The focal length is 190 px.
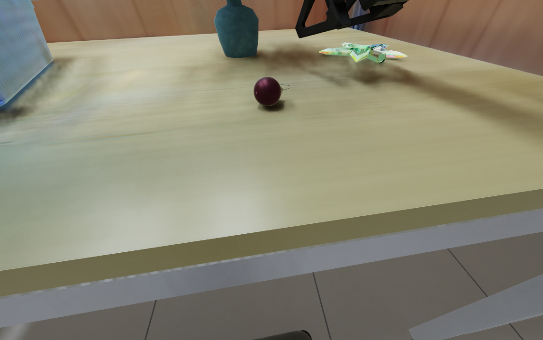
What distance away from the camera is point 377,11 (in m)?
0.205

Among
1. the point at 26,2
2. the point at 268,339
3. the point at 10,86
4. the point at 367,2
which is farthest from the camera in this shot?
the point at 268,339

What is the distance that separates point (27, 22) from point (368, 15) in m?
0.535

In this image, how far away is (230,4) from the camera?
31.2cm

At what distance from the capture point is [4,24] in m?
0.256

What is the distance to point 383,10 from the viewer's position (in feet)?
0.662

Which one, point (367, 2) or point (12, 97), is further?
point (12, 97)

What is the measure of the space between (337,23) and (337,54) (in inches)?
6.65

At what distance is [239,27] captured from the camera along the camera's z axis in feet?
1.026

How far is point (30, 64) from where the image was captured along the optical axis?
0.292 metres

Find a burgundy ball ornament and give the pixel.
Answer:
[269, 87]

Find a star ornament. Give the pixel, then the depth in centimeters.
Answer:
[356,51], 31.8 centimeters

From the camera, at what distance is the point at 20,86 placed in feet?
0.840

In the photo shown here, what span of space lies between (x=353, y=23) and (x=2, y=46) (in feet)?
1.494

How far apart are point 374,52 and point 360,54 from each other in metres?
0.023

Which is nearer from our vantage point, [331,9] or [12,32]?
[331,9]

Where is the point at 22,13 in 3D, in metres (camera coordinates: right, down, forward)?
(-0.386, -0.247, 0.305)

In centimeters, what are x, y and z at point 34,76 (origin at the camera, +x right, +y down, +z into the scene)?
(-35.4, -14.5, 29.8)

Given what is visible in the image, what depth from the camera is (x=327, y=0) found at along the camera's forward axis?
19.1cm
